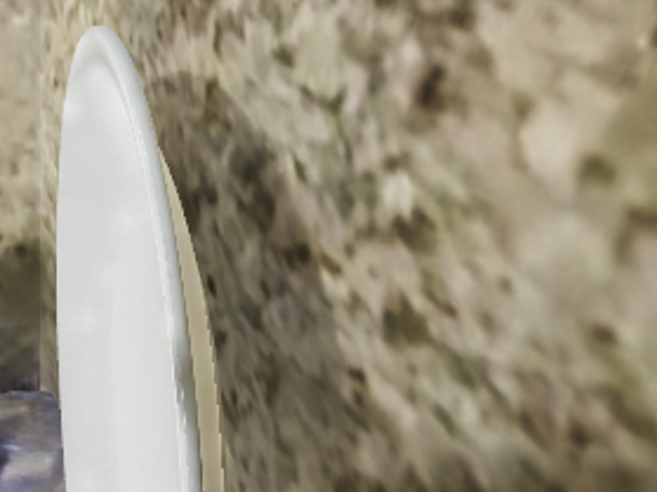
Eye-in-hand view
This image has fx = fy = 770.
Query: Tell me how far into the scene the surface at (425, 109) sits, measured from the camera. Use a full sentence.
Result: The z-distance from the camera to the surface at (425, 109) is 0.17 metres.
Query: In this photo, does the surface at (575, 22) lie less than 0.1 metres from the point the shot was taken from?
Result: No
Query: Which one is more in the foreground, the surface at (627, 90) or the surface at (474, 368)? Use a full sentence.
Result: Measured from the camera, the closer of the surface at (627, 90) and the surface at (474, 368) is the surface at (627, 90).
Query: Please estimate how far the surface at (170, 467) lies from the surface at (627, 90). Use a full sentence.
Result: The vector from the surface at (170, 467) to the surface at (627, 90) has a length of 0.16 metres.
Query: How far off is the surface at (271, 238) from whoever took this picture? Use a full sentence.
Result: From the viewpoint of this photo, the surface at (271, 238) is 0.24 metres away.
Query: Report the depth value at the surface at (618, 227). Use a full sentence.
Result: From where the picture was taken, the surface at (618, 227) is about 0.14 metres away.
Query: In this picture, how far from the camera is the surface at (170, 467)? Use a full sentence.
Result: In camera coordinates, the surface at (170, 467) has a depth of 0.23 metres.
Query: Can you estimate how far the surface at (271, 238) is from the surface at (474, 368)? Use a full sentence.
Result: The Euclidean distance from the surface at (474, 368) to the surface at (271, 238) measures 0.09 metres.
